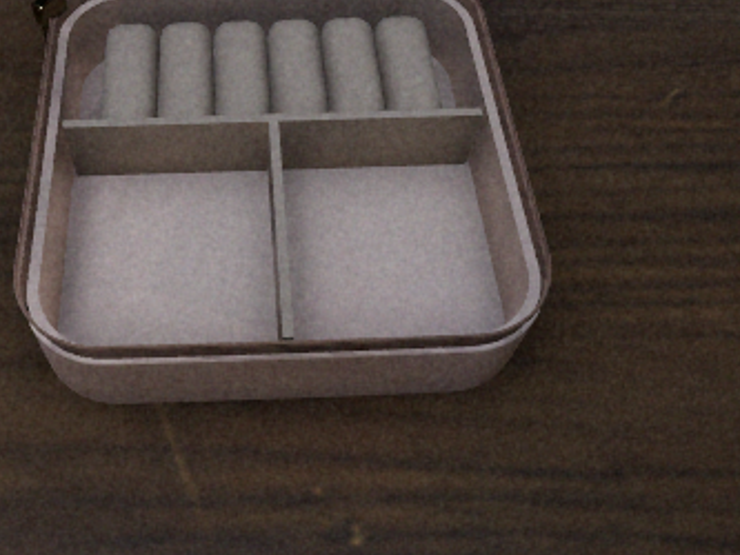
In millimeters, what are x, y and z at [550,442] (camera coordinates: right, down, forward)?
(33, 31, 165)

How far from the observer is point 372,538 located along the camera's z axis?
0.151 meters

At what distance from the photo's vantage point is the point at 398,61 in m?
0.184

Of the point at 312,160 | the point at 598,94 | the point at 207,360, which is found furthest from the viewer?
the point at 598,94

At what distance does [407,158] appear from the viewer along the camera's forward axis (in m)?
0.188

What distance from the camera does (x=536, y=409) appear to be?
0.551 ft

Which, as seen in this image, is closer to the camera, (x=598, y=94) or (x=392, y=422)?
(x=392, y=422)

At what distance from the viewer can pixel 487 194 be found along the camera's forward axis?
7.09 inches

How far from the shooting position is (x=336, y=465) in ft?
0.515

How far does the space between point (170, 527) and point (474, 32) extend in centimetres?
12.5

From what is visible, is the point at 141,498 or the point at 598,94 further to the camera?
the point at 598,94

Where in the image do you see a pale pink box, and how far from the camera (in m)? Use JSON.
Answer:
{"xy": [183, 154], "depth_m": 0.176}

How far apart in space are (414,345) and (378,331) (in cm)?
2.3

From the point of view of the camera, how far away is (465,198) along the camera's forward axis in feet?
0.615

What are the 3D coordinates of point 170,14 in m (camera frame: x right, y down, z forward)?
(-0.048, -0.064, 0.190)

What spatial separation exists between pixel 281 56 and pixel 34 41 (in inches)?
2.80

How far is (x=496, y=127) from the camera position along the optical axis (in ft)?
0.575
